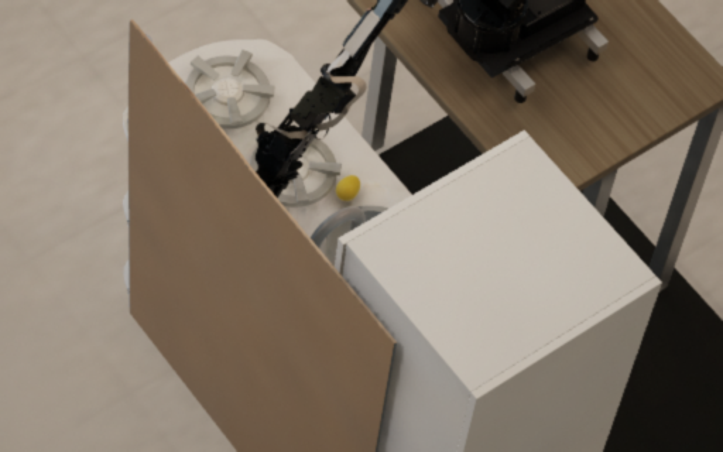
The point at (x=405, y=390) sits 3.20 m from the camera.
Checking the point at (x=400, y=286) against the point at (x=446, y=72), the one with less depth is the point at (x=400, y=286).
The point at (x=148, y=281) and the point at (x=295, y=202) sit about 0.39 m from each other.
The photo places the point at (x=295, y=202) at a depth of 3.58 m.
